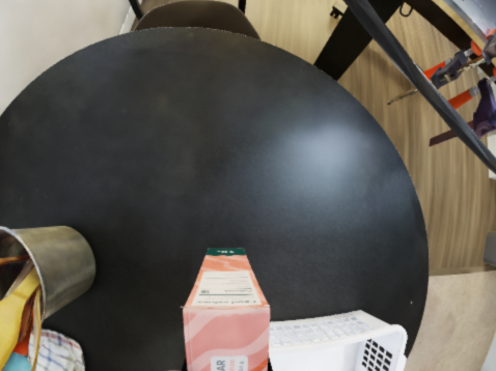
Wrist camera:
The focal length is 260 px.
1. Which way to the silver metal utensil holder at 64,255 from the tool tip, left or right?
left
2. From the wrist camera's point of view, how high or low is the wide wooden spatula at 1,333 relative to the gripper's aim (cm)?
5.3 cm down
3. Does the wooden spatula at 38,324 sit on the left-hand side of the gripper in this picture? Write 1 for yes and 0 for no.
1
4. How far does the hand have to reach forward to get level with the wide wooden spatula at 1,333 (cm)?
4.2 cm
